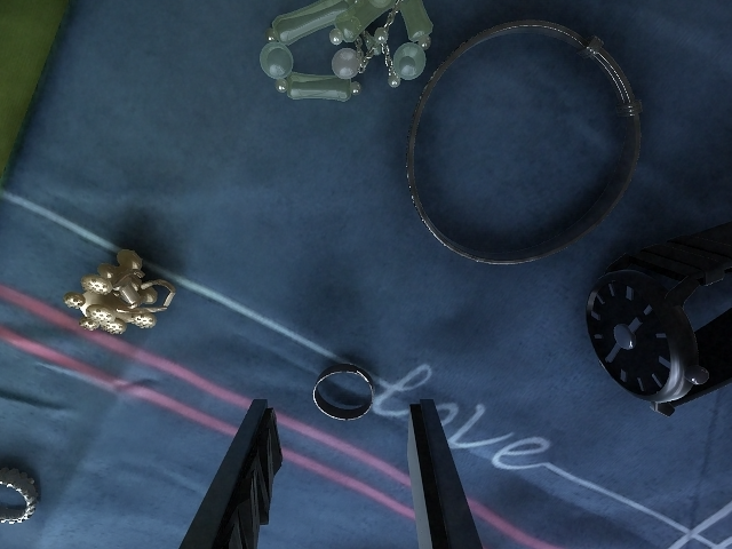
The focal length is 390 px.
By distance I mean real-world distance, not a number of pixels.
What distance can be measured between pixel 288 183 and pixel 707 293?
130 millimetres

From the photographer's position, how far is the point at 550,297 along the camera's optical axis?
120mm

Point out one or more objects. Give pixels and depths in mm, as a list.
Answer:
- bangle (605, 204): 104 mm
- dark metal ring (325, 405): 131 mm
- black wristwatch (662, 373): 94 mm
- sparkly silver ring (24, 487): 141 mm
- green jade bracelet (361, 13): 85 mm

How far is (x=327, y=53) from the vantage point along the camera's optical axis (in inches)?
3.75

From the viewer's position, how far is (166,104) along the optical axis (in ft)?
0.332

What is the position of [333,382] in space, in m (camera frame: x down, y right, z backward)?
(0.037, -0.011, -0.131)

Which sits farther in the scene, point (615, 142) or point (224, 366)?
point (224, 366)

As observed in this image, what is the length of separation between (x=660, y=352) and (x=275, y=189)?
107 mm

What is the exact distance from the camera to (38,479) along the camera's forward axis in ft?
0.470

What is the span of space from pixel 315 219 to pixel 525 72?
6.7 cm

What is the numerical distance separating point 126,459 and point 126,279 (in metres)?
0.081

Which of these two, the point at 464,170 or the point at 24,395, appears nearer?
the point at 464,170

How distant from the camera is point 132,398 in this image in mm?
133

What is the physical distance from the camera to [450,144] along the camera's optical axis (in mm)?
104

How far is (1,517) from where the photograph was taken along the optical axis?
14.4 cm

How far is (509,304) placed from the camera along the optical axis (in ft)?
0.396

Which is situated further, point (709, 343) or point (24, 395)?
point (24, 395)

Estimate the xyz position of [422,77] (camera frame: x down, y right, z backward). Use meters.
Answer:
(-0.050, 0.014, -0.098)
